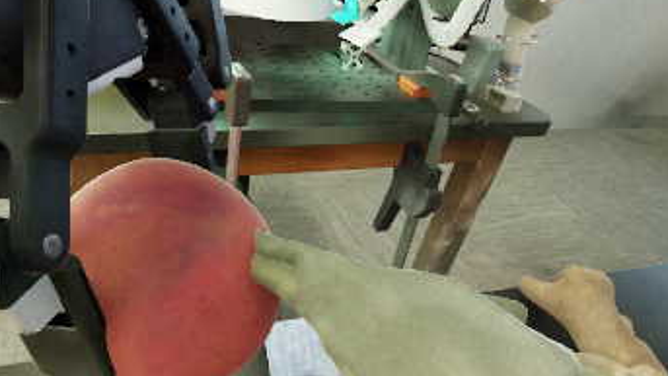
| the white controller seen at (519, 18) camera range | 60.3cm |
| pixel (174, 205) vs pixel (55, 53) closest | pixel (55, 53) |
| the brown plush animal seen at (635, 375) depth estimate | 32.0cm |
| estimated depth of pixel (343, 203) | 201.8cm |
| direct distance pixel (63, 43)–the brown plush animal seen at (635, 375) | 38.3cm |
